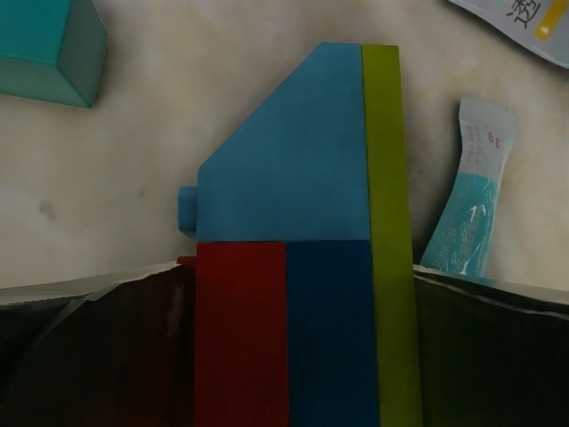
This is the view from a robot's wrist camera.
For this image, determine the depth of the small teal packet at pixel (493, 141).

12.5 centimetres

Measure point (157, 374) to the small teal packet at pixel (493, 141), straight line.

11.7 centimetres

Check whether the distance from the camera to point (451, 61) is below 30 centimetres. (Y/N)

Y

